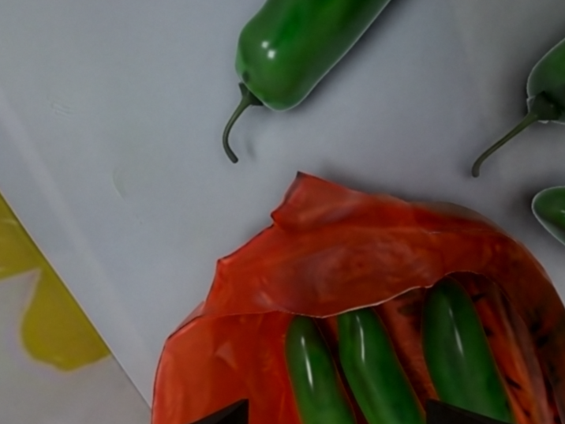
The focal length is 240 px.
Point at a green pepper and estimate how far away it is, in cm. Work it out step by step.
Position in the image: (367, 382)
Edge pixels: (365, 416), (415, 393)
Span in pixels = sqrt((415 - 365)^2 + (416 - 393)^2) = 55 px
Actual span ≈ 3.3 cm
Distance = focal length * actual span / span in pixels = 240 * 3.3 / 55 = 14.4 cm
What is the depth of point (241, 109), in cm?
12.5
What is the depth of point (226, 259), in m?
0.135
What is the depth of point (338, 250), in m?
0.110
